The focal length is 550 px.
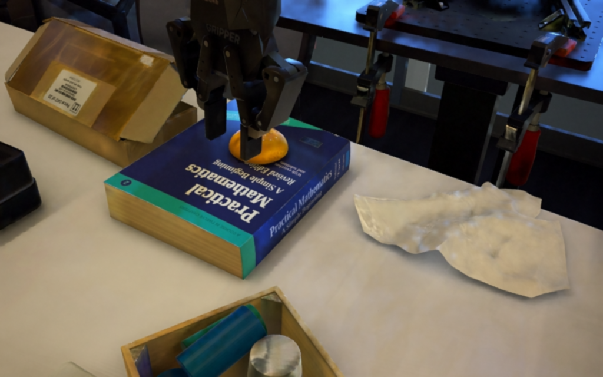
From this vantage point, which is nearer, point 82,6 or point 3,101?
point 3,101

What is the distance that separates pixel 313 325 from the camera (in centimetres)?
50.4

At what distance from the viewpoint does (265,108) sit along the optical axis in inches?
16.87

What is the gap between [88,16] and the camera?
5.507 ft

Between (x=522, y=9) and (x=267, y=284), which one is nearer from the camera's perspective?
(x=267, y=284)

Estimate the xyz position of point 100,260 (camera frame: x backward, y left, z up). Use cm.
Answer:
(-56.2, 20.6, -7.4)

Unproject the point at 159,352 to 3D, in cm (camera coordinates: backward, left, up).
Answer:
(-42.1, 10.9, -12.6)

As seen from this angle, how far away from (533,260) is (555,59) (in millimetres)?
246

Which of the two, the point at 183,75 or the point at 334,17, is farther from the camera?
the point at 334,17

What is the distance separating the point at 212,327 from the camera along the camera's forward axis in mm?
413

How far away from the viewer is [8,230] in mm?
594

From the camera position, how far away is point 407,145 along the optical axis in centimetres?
224.4

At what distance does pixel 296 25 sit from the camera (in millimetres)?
753

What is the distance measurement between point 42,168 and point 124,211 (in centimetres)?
17.2

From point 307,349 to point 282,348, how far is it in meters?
0.04

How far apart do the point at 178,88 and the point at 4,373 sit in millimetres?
369

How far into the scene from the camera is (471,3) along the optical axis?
2.608 ft

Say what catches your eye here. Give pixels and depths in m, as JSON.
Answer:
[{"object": "white wipe", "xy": [457, 231], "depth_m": 0.581}, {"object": "blue cylinder", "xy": [232, 343], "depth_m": 0.385}, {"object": "brown cardboard box", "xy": [60, 73], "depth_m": 0.745}]
